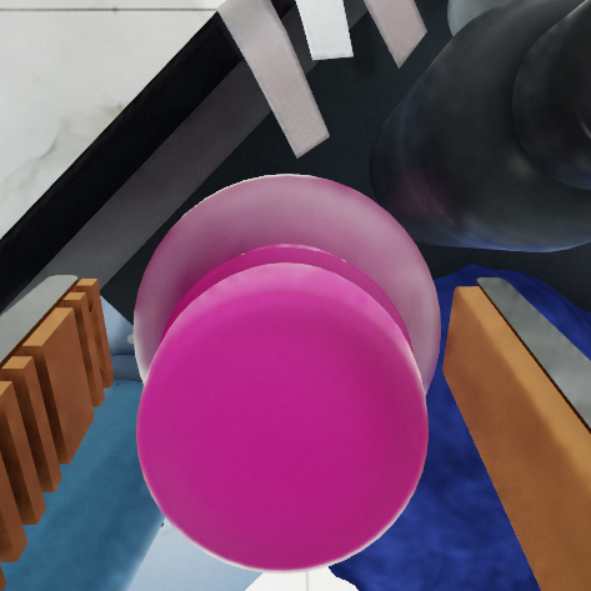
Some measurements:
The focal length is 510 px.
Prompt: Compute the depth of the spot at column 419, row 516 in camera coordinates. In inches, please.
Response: 7.1 in

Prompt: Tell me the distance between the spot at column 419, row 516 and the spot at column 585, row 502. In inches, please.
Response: 6.1 in

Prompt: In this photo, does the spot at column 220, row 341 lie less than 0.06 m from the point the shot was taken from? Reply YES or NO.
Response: YES

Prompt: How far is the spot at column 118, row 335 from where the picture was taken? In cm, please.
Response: 67.7 cm

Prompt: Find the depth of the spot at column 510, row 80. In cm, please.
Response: 9.4 cm

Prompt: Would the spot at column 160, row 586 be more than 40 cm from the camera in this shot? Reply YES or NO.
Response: YES

